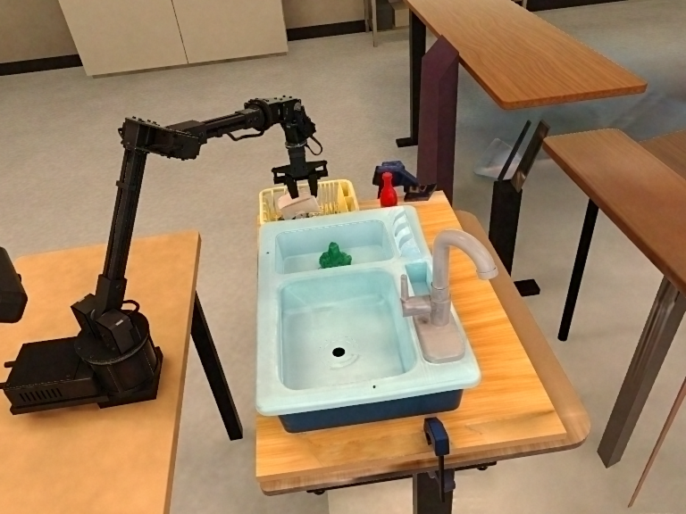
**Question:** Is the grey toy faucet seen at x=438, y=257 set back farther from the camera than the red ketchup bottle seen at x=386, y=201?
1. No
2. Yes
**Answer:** 1. No

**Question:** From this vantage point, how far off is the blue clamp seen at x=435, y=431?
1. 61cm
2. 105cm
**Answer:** 1. 61cm

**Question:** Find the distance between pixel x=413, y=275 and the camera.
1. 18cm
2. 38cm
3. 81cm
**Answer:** 3. 81cm

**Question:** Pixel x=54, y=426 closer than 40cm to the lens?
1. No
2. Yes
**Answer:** 1. No

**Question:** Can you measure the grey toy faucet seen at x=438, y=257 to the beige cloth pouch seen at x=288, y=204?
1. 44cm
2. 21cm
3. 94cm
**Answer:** 1. 44cm

